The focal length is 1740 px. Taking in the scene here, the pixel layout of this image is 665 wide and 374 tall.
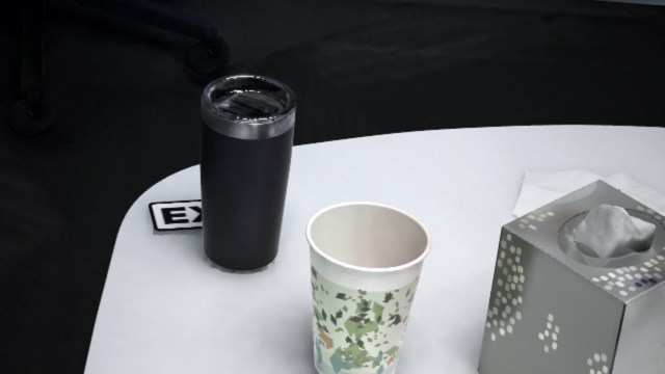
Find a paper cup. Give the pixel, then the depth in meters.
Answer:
[370, 317], 1.209 meters

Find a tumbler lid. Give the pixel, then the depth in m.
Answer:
[249, 103], 1.312 m

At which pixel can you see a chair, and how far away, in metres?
[203, 28], 3.039 metres

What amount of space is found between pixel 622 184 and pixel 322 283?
398 mm

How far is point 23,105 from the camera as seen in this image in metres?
2.82

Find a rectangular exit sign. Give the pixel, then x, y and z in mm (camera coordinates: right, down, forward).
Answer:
(187, 215), at (-119, 23, 1420)

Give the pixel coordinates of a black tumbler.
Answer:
[240, 198]

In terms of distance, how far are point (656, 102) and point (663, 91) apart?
0.152ft

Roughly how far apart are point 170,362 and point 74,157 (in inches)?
62.47

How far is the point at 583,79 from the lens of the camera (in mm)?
3186

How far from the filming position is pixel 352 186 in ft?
4.88

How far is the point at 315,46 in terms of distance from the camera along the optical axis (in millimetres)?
3210

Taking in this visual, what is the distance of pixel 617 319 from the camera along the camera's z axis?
1.16 metres

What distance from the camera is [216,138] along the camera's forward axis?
1.30 metres

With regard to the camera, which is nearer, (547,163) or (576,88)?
(547,163)

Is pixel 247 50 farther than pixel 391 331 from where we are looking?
Yes

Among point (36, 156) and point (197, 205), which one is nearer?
point (197, 205)

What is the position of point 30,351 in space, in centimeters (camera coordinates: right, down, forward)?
(-41.3, 22.5, 237.4)

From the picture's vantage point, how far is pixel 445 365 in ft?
4.22

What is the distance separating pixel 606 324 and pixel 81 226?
158.1 centimetres

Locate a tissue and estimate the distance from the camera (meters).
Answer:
[602, 235], 1.187 meters

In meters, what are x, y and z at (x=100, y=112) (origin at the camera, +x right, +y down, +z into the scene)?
(-0.393, -0.126, 2.938)

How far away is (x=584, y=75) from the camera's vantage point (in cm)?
320.0
